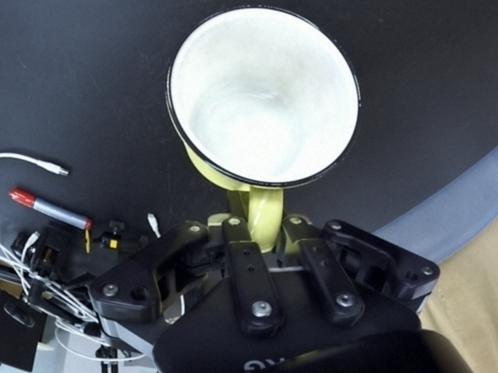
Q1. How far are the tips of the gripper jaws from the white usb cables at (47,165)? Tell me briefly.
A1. Approximately 10 inches.

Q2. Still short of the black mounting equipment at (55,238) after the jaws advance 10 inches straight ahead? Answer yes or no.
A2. no

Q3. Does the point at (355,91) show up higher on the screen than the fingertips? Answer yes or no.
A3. Yes.

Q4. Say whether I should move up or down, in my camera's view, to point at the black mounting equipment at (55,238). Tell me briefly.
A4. Down, toward the black mounting equipment at (55,238).

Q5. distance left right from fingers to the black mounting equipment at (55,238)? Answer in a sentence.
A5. My estimate is 10 inches left.

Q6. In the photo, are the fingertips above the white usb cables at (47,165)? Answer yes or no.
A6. No.

